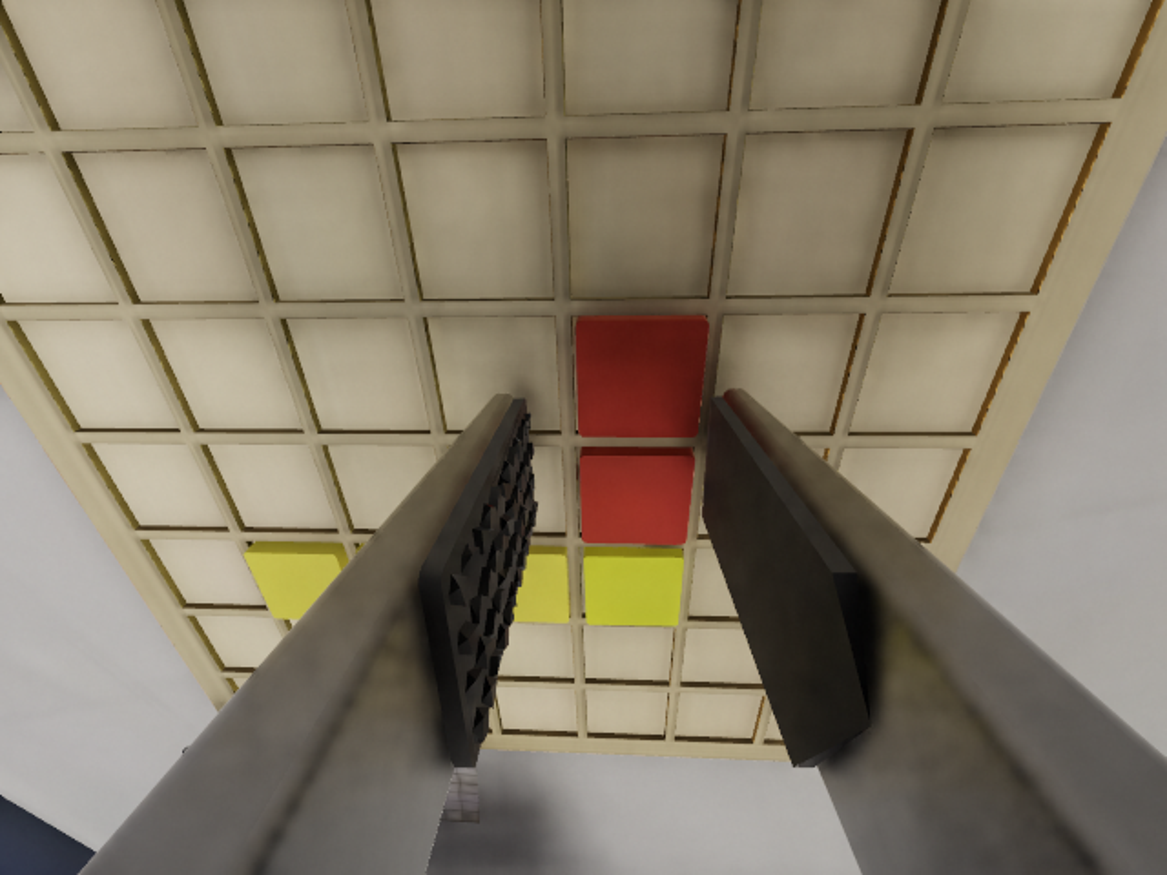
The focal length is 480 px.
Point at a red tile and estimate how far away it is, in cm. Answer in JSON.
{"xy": [615, 374], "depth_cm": 9.6}
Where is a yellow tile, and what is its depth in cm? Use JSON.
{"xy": [631, 575], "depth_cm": 12.3}
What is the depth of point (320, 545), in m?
0.13
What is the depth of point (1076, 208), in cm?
8.2
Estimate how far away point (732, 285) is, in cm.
9.2
